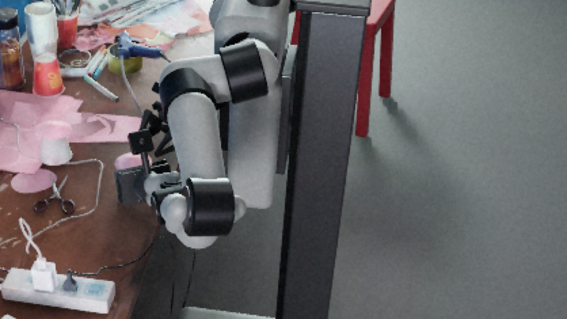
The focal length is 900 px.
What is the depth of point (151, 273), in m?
2.757
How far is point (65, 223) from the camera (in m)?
1.789
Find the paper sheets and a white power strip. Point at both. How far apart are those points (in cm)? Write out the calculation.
Paper sheets: at (177, 21), depth ~ 246.2 cm
White power strip: at (22, 278), depth ~ 161.2 cm
Offset across the image ~ 64.5 cm
Depth offset = 246.2 - 161.2 = 85.0 cm
Straight-line distance = sqrt(offset across the image**2 + depth offset**2) = sqrt(64.5**2 + 85.0**2) = 106.7 cm
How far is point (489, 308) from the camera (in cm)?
267.5
